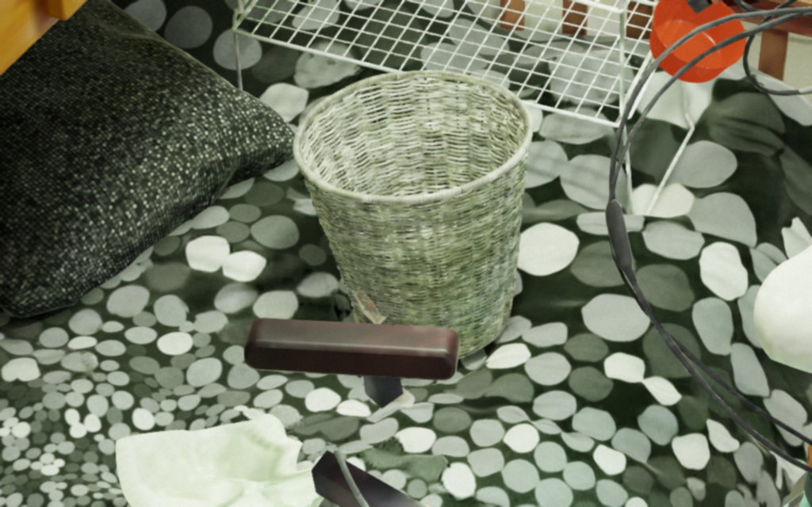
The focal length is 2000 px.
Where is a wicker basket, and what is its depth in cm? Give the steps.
Location: (473, 243)
Edges: (310, 198), (520, 222)
Apparent size = √((520 − 310)² + (222 − 198)²) = 211 px
Physical size ≈ 24.7 cm
Distance = focal length × physical size ÷ apparent size = 2000 × 24.7 ÷ 211 = 234.1 cm
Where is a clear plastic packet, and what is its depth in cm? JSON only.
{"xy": [366, 310], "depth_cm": 235.3}
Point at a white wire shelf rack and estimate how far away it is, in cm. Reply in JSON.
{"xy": [381, 67], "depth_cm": 259.8}
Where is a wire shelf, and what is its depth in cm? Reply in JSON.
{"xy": [621, 9], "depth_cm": 236.9}
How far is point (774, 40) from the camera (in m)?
2.797
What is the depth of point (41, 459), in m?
2.296
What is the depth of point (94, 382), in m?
2.378
